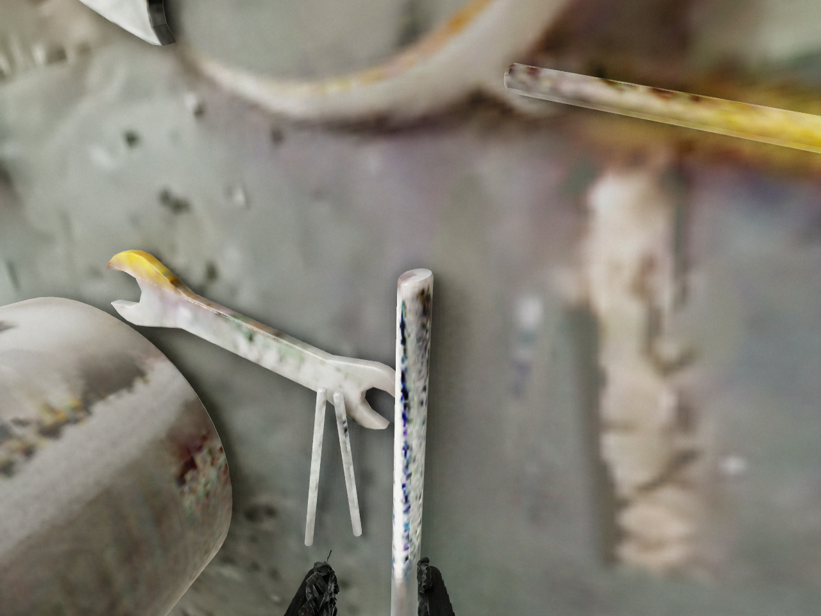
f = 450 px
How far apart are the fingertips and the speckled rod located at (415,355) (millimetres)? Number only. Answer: 55
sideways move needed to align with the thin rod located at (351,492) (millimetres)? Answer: 8 to the left
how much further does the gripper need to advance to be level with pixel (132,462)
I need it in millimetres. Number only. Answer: 16
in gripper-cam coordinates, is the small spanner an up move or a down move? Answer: up
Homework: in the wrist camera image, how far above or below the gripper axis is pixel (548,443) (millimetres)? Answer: 28 up
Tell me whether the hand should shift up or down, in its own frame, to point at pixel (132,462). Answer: up
